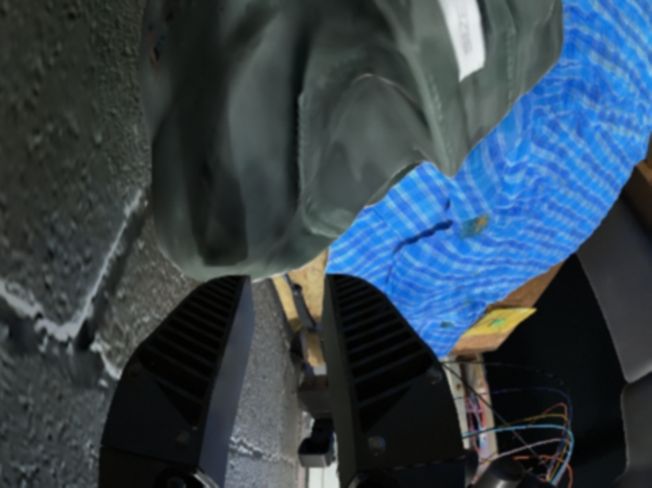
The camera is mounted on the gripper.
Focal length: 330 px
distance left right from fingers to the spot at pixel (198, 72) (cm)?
2.8 centimeters to the left.
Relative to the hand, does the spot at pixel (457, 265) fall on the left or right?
Right.
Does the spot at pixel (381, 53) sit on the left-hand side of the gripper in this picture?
No.
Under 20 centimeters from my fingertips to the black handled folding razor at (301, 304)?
No.
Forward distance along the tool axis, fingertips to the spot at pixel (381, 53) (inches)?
1.2 inches.
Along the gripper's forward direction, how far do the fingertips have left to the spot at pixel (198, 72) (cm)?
3.0 centimeters.
